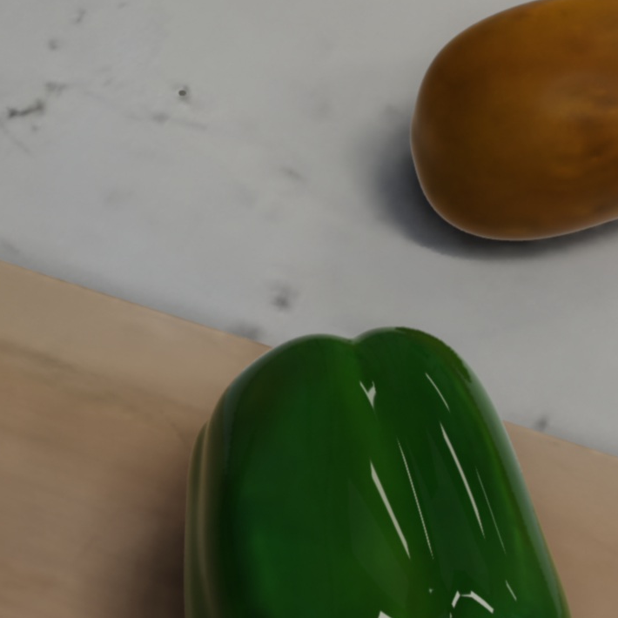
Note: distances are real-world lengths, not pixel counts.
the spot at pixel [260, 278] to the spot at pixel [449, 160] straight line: 2.4 inches
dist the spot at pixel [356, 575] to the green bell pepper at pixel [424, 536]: 0.6 inches
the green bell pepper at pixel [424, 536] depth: 8.8 inches
